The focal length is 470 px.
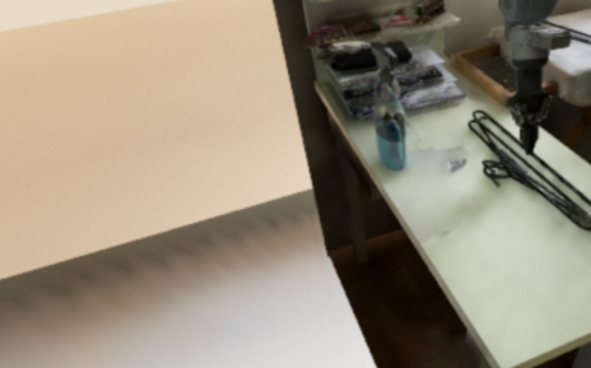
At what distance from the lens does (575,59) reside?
1086mm

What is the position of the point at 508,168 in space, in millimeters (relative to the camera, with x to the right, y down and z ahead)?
(450, -33, 897)

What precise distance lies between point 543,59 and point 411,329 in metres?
0.97

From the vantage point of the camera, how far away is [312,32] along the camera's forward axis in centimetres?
123.3

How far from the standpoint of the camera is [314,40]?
1204 mm

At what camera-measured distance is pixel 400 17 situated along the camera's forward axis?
4.150 feet

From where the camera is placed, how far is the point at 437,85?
1.17 m

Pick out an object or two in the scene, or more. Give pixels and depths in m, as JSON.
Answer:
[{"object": "dark hanger", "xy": [517, 167], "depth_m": 0.861}]

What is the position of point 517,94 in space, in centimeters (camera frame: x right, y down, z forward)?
(44.7, -17.9, 85.7)

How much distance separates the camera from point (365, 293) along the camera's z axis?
1.63 meters

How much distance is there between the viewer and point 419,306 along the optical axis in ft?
5.02

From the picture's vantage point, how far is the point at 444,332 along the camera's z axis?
143.0 cm
